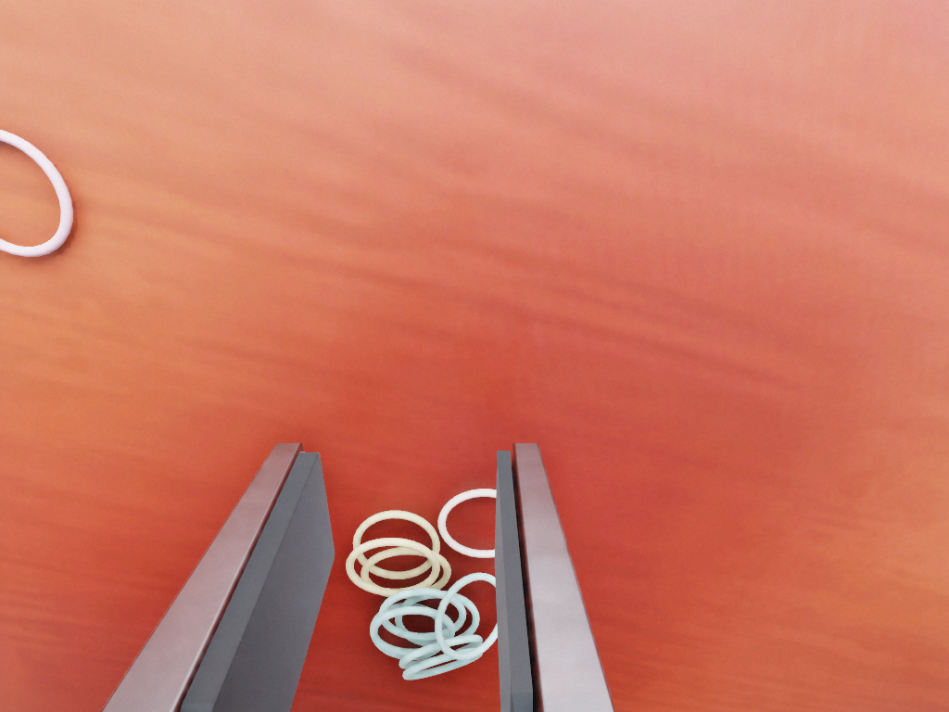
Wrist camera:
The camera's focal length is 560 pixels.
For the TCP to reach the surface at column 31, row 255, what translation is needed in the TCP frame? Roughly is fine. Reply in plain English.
0.07 meters to the left, 0.04 meters up and 0.02 meters forward.
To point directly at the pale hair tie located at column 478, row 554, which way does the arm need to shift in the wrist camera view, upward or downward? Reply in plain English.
Nudge it down.
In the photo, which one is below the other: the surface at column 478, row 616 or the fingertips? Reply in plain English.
In the photo, the surface at column 478, row 616 is below the fingertips.
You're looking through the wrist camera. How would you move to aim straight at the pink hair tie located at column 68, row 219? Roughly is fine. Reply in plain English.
Jog 0.06 meters to the left and 0.04 meters up.
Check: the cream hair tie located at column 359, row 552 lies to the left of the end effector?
yes
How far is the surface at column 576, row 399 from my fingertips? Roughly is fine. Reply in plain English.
Around 0.04 meters to the surface at column 576, row 399.
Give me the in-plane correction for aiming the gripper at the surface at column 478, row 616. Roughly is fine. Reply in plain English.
0.01 meters to the right and 0.05 meters down in the gripper frame.
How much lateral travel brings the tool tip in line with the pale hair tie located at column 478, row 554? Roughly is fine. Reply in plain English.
0.01 meters to the right, approximately.
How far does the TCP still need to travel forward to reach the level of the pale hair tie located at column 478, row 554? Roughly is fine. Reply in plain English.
About 0.02 meters, forward only.
